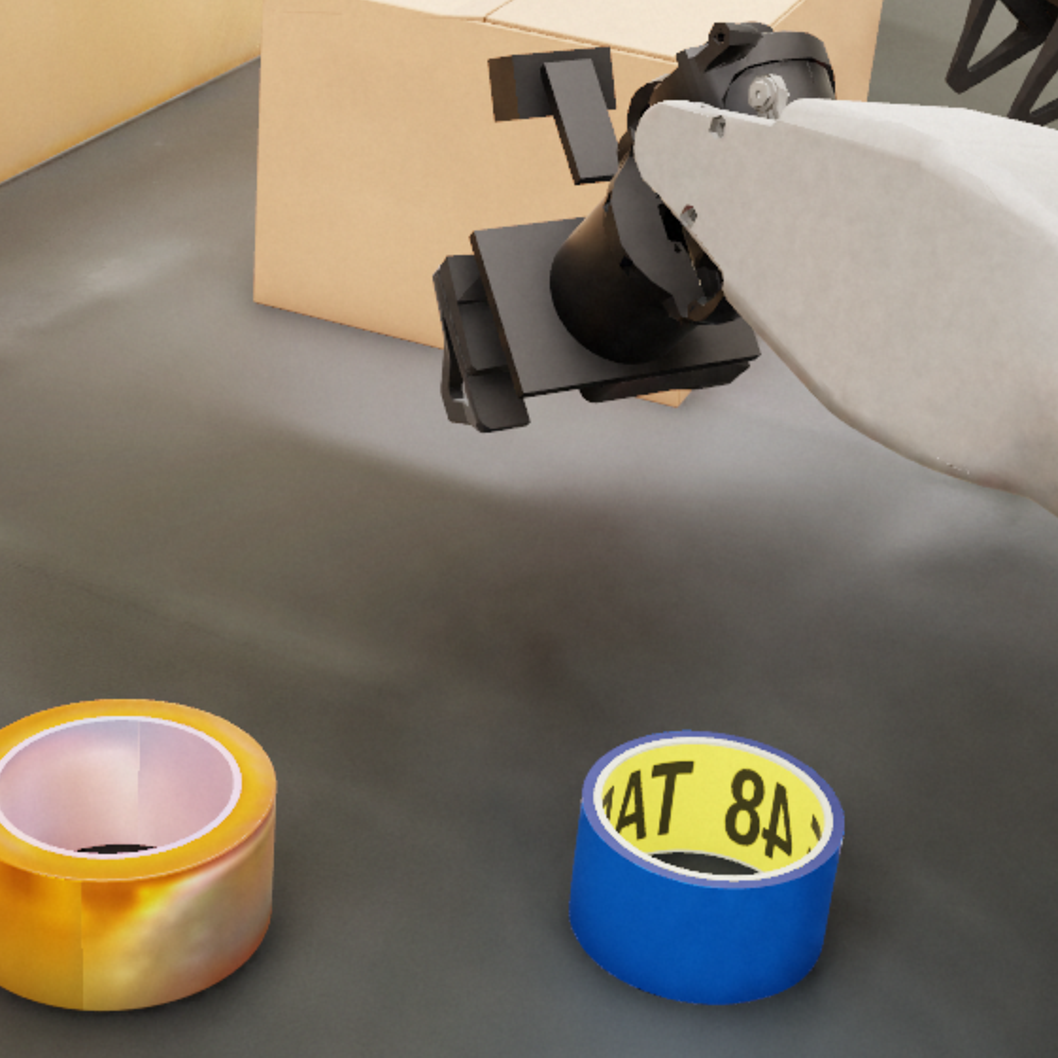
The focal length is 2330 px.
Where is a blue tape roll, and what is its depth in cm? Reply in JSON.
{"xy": [781, 805], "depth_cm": 81.9}
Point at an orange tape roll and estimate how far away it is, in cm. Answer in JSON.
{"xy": [4, 790], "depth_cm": 76.1}
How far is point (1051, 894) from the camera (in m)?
0.843
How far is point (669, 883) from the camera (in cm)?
74.9
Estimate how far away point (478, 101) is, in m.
1.129
